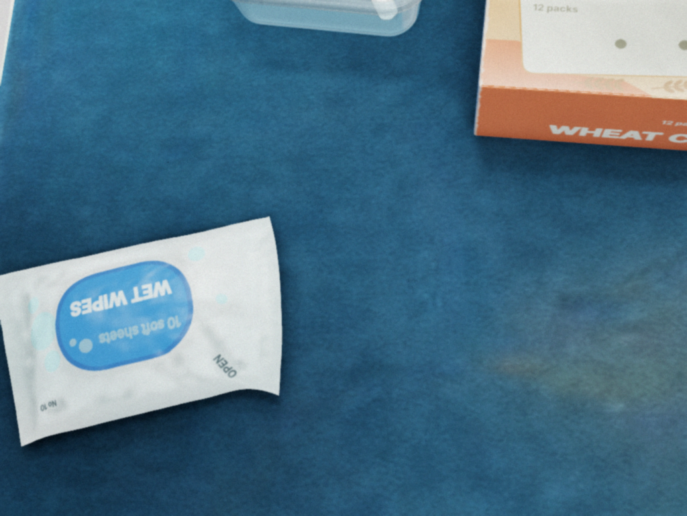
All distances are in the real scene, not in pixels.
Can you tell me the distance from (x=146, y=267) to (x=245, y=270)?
0.152 feet

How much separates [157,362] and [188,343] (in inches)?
0.63

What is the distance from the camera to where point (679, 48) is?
33.9 centimetres

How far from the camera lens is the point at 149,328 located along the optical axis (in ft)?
1.193

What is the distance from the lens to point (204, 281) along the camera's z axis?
0.369 meters

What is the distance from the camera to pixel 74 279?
378mm

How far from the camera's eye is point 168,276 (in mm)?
371

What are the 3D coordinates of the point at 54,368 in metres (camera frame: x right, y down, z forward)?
(-0.134, 0.051, 0.369)

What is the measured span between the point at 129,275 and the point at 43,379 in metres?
0.063

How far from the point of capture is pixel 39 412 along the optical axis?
37.1 centimetres

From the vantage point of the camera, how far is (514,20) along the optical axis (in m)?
0.353

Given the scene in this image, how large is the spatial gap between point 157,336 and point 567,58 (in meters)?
0.220

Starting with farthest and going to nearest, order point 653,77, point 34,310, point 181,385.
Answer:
1. point 34,310
2. point 181,385
3. point 653,77

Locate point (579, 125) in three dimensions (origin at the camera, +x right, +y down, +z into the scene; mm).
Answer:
(109, -61, 367)

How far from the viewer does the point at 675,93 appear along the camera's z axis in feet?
1.095

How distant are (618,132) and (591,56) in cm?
4.3

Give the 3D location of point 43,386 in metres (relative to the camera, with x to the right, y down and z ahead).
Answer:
(-0.141, 0.060, 0.372)

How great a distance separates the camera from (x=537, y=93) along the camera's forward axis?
0.344 meters

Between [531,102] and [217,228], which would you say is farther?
[217,228]

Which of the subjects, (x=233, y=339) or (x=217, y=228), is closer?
(x=233, y=339)

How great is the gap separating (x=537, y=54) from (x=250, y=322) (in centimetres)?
17.6

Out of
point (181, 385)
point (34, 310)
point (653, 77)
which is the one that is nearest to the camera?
point (653, 77)
